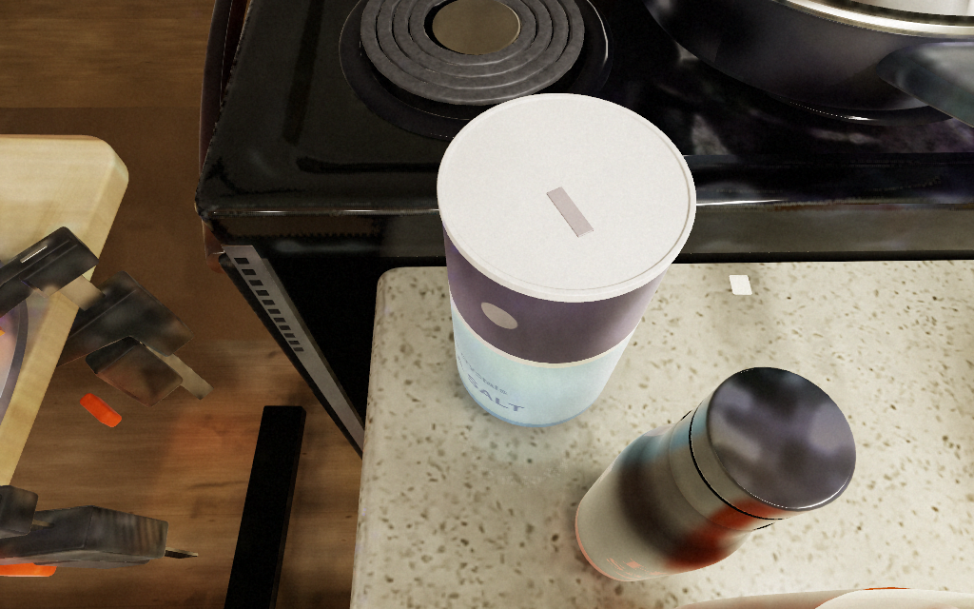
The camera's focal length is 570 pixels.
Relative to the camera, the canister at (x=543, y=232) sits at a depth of 7.1 in.
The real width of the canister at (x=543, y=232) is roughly 3.2 in.
